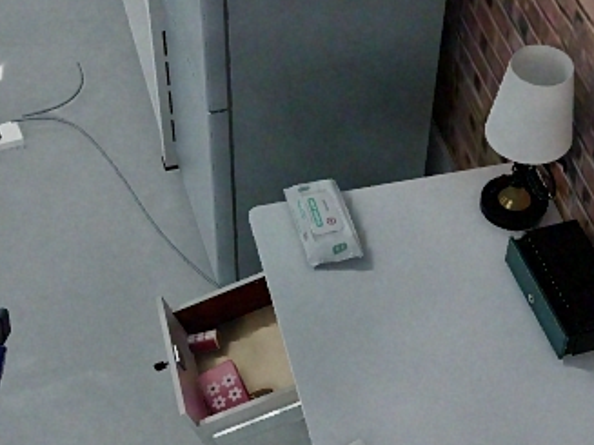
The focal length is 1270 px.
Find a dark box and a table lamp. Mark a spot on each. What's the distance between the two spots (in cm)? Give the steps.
Dark box: pixel (547, 260), depth ≈ 234.7 cm
Table lamp: pixel (529, 117), depth ≈ 226.8 cm
Gap in the image plane ≈ 26.4 cm
Depth gap = 234.7 - 226.8 = 7.9 cm
Straight-line distance = √(gap in the image plane² + depth gap²) = √(26.4² + 7.9²) = 27.6 cm
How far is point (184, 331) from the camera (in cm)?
271.7
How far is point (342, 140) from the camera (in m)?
3.02
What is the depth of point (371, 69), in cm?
286.5
